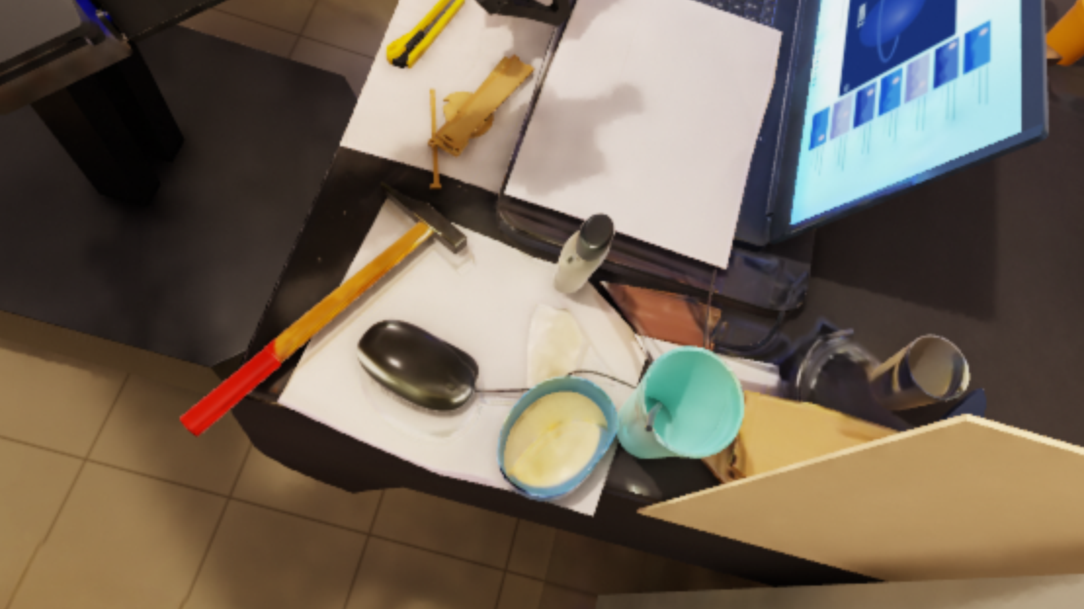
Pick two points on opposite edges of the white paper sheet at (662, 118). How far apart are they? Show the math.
Real span ≈ 21.5 cm
Opposite edges: (546, 78), (753, 149)
Apparent span = √((753 − 546)² + (149 − 78)²) = 219 px
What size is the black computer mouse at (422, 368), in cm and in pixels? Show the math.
Real span ≈ 10.1 cm
Opposite edges: (361, 336), (470, 394)
Apparent span = √((470 − 361)² + (394 − 336)²) = 123 px
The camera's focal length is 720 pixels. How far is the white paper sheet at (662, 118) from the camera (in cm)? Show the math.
Distance from the camera = focal length × real span ÷ apparent span = 720 × 21.5 ÷ 219 = 70.7 cm
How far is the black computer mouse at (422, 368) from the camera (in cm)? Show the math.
Distance from the camera = focal length × real span ÷ apparent span = 720 × 10.1 ÷ 123 = 59.1 cm
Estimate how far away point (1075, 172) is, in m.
0.816
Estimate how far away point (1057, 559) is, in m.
0.453
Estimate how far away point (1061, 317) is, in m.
0.740
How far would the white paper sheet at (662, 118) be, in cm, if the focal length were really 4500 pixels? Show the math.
Distance from the camera = focal length × real span ÷ apparent span = 4500 × 21.5 ÷ 219 = 441.8 cm
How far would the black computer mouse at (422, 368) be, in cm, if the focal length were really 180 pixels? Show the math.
Distance from the camera = focal length × real span ÷ apparent span = 180 × 10.1 ÷ 123 = 14.8 cm
